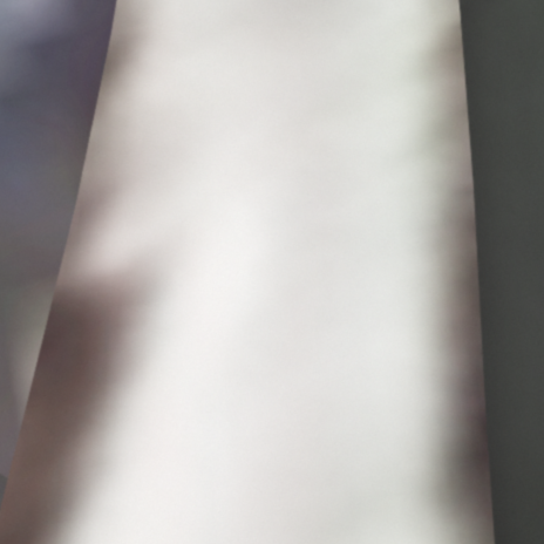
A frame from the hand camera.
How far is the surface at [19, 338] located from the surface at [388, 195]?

125 millimetres

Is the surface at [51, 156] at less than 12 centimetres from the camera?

no

